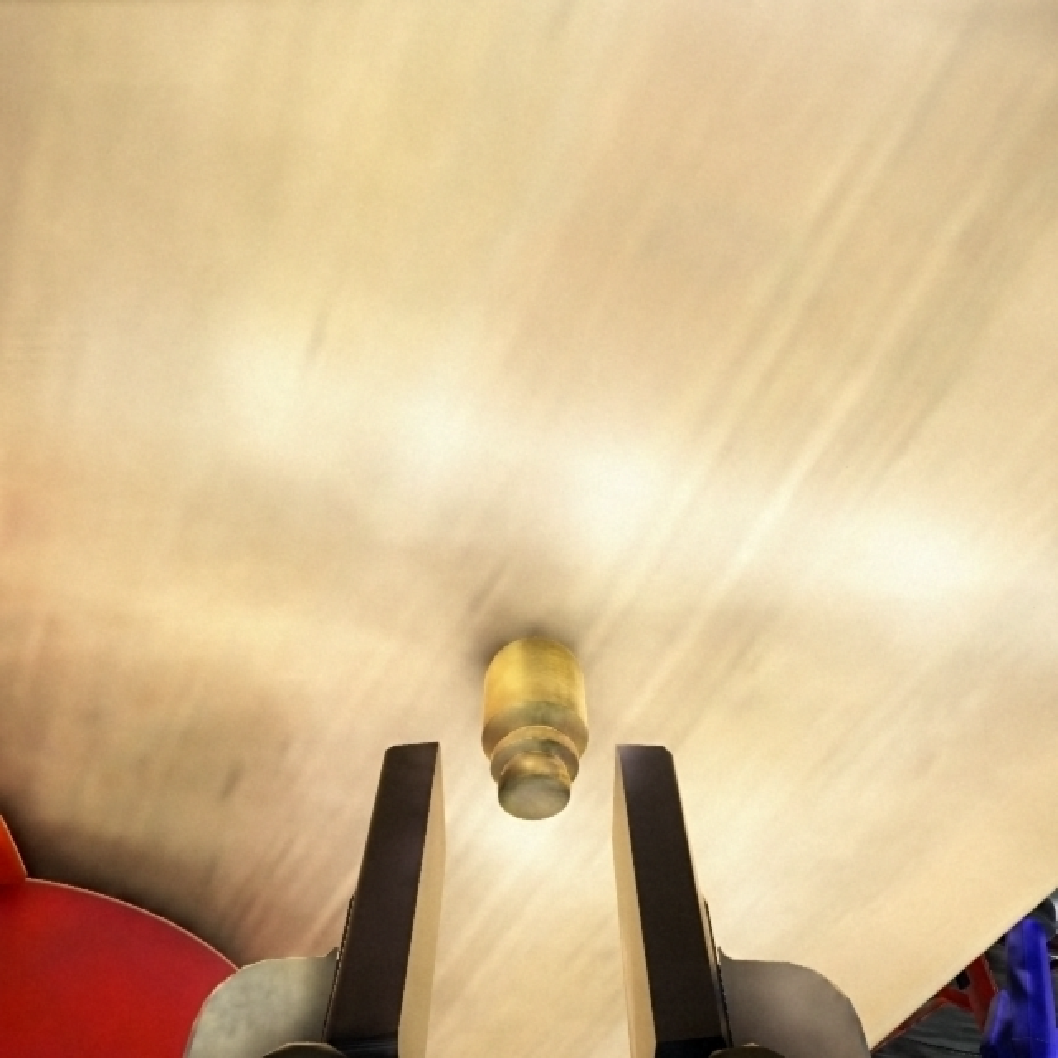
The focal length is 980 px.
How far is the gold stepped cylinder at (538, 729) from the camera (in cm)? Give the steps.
Real span ≈ 1.3 cm
Edge pixels: (482, 729), (586, 729)
Span in the image = 586 − 482 = 104 px
Distance = focal length × real span ÷ span in the image = 980 × 1.3 ÷ 104 = 12.2 cm
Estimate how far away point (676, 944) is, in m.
0.09
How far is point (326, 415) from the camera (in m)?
0.12
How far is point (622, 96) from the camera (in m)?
0.10
